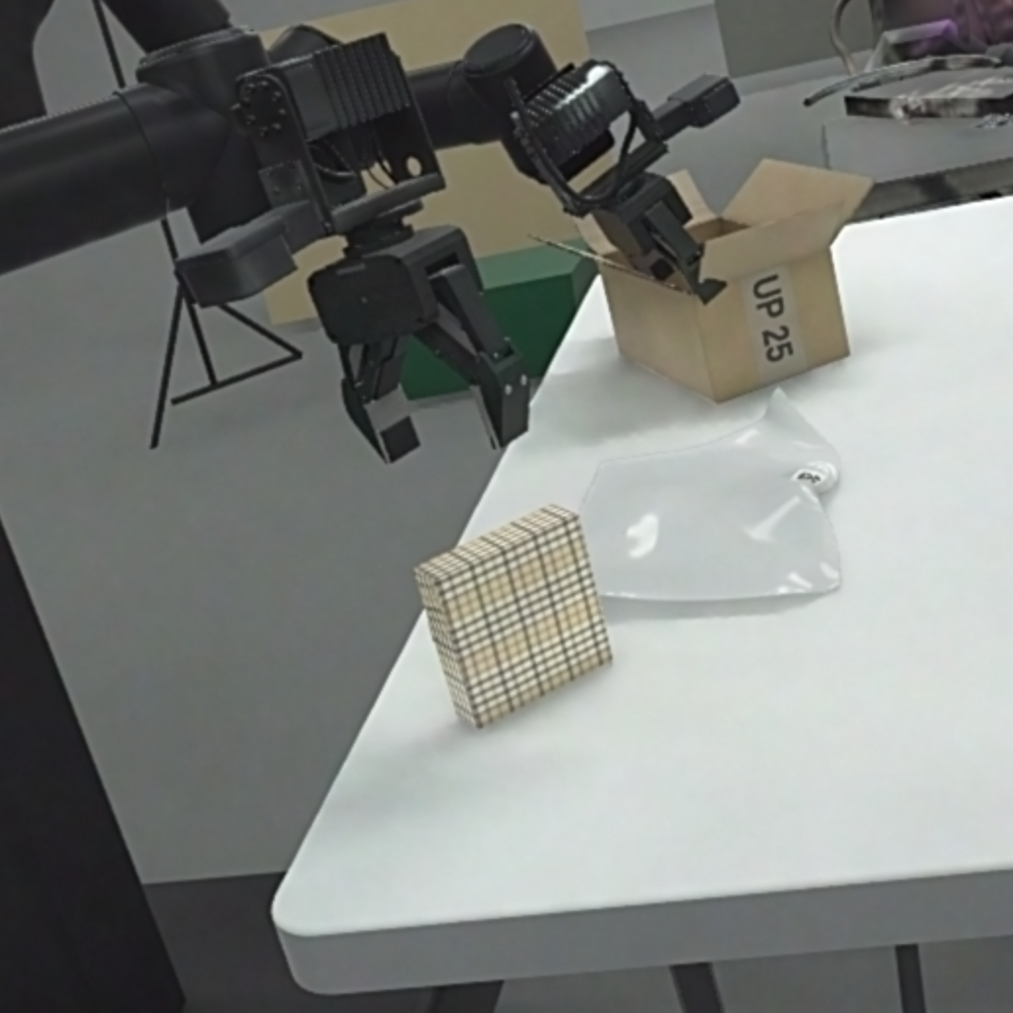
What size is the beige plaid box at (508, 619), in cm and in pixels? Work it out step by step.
Real span ≈ 10.4 cm
Edge pixels: (437, 652), (594, 580)
Span in the image = sqrt((594 - 437)^2 + (652 - 580)^2) = 173 px
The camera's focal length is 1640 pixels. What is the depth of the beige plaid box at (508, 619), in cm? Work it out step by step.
Distance from the camera = focal length * real span / span in the image = 1640 * 10.4 / 173 = 98.6 cm
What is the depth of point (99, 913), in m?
1.57
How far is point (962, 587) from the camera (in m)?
1.01
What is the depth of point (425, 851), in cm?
87.1
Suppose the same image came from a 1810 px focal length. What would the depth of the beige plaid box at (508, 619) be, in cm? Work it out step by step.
Distance from the camera = focal length * real span / span in the image = 1810 * 10.4 / 173 = 108.8 cm
